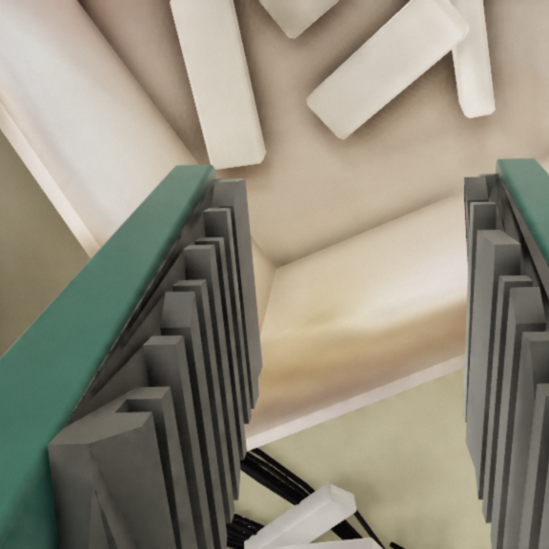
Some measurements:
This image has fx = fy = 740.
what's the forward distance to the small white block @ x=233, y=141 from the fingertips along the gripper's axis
approx. 2.6 inches

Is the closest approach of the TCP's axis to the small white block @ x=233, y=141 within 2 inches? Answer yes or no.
yes

